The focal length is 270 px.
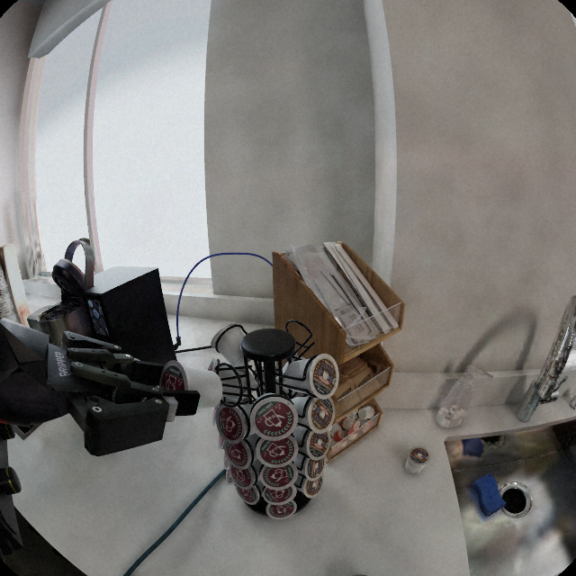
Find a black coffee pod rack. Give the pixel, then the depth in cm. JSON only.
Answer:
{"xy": [265, 349], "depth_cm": 29.6}

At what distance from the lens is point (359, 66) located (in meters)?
0.725

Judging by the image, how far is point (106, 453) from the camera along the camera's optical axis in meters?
0.107

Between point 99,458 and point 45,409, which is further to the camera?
point 99,458

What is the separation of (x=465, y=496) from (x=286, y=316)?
68.0cm

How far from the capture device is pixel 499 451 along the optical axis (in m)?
0.491

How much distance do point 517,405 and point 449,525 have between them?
44.7 cm

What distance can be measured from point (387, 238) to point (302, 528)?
2.061 ft

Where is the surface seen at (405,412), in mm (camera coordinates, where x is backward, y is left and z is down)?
(-600, -300, 318)

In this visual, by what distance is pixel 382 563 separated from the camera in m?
0.254

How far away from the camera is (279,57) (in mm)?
764

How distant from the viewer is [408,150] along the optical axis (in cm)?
45.1

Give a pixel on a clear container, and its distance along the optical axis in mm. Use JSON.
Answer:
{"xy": [454, 409], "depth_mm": 505}

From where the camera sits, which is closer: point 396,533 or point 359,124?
point 396,533

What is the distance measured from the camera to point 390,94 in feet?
1.486

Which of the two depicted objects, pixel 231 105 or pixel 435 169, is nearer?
pixel 435 169

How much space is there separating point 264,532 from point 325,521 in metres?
0.108

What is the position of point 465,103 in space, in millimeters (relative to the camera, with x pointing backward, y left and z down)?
(-384, -366, -378)

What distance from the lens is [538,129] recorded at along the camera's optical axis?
348 mm
